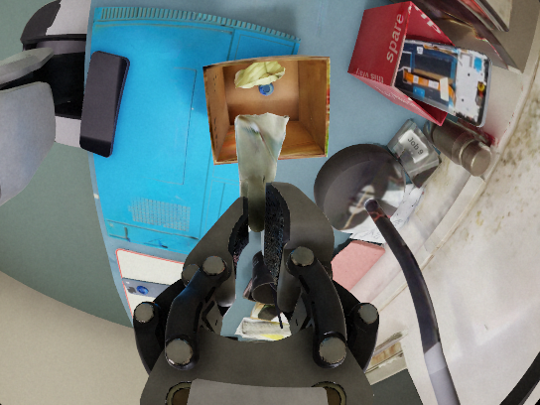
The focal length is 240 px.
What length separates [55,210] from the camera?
1.31 m

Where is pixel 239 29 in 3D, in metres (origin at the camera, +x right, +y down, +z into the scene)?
(-0.036, -0.227, 0.262)

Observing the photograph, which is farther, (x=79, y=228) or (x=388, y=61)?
(x=79, y=228)

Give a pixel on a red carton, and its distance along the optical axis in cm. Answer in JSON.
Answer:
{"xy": [395, 21], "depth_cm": 18.4}

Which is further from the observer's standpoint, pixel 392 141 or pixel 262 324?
pixel 262 324

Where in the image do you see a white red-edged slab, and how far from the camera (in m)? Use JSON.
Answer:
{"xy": [148, 264], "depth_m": 0.520}

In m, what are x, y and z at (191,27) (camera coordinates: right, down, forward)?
(-0.100, -0.234, 0.253)

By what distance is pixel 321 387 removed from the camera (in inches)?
2.16

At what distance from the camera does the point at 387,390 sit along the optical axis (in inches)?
13.36

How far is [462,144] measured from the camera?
27.2 centimetres

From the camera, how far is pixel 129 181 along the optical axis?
1.266 ft

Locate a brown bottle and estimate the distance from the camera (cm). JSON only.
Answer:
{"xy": [455, 141], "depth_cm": 28.0}

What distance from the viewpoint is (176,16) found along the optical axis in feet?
0.79

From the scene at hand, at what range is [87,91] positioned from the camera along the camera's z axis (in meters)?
0.27

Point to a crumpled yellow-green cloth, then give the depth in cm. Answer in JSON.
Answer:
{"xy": [272, 72], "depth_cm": 26.5}

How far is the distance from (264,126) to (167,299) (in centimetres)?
9.7

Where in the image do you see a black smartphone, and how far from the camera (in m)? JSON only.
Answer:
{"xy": [103, 100], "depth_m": 0.288}

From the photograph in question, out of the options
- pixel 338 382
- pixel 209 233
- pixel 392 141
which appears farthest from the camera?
pixel 392 141

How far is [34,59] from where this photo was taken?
25.1 cm

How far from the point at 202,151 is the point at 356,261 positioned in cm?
39.2

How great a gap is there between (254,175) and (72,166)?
156.2 cm

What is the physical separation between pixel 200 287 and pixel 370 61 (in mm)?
296
